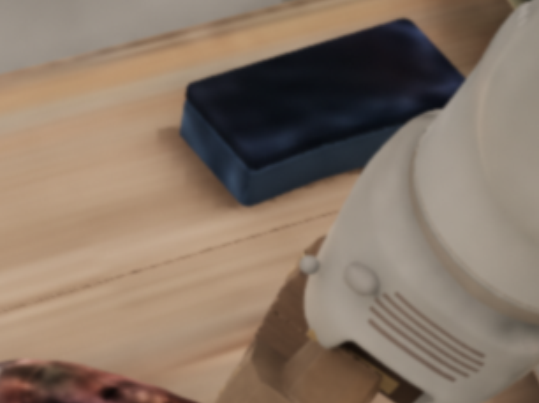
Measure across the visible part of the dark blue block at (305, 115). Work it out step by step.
True size ≈ 12.9 cm
Endpoints: (195, 153), (454, 66)
Size in pixels = sqrt((454 - 195)^2 + (153 - 66)^2) = 273 px
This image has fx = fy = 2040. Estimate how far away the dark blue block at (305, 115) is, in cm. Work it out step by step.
Depth = focal length * true size / size in pixels = 2040 * 12.9 / 273 = 96.4 cm
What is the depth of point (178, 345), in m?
0.847
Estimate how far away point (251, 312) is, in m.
0.863
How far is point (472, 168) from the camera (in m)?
0.595
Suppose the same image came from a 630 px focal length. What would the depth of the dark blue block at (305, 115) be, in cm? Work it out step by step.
Depth = focal length * true size / size in pixels = 630 * 12.9 / 273 = 29.8 cm
